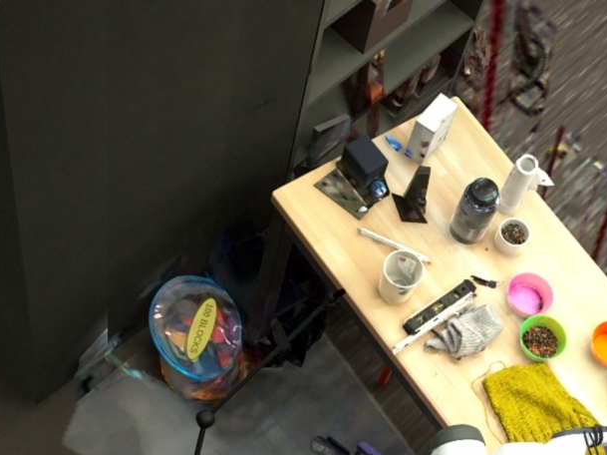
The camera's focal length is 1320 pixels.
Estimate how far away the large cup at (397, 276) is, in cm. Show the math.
Real size ≈ 13.7 cm
Edges: (383, 297), (414, 253)
Size in the image = √((414 − 383)² + (297 − 253)²) = 54 px
Distance = focal length × real size / size in the image = 1320 × 13.7 / 54 = 334.9 cm
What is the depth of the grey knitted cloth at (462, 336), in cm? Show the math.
Real size ≈ 15.4 cm
Edges: (447, 352), (492, 307)
Size in the image = √((492 − 447)² + (352 − 307)²) = 64 px
Distance = focal length × real size / size in the image = 1320 × 15.4 / 64 = 317.6 cm
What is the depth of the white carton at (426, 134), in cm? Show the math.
Real size ≈ 19.0 cm
Edges: (409, 158), (451, 100)
Size in the image = √((451 − 409)² + (158 − 100)²) = 72 px
Distance = focal length × real size / size in the image = 1320 × 19.0 / 72 = 348.3 cm
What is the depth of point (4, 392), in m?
3.944
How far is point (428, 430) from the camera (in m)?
4.139
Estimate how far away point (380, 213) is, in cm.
334.1
